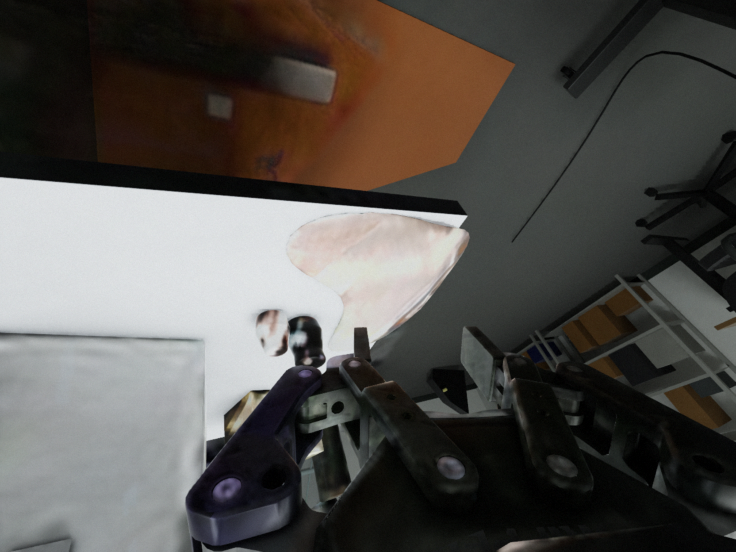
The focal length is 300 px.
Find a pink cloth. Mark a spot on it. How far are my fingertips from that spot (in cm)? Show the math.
Where the fingertips would meet: at (413, 342), depth ≈ 17.0 cm
Pink cloth: at (402, 264), depth ≈ 41.4 cm
Ahead = object depth - fingertip depth = 41.4 - 17.0 = 24.4 cm
Right of the fingertips ≈ 2.2 cm
Down from the fingertips ≈ -5.2 cm
Straight-line distance = √(ahead² + right² + down²) = √(24.4² + 2.2² + (-5.2)²) = 25.0 cm
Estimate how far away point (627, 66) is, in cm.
105.3
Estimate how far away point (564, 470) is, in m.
0.067
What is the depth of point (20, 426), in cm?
27.7
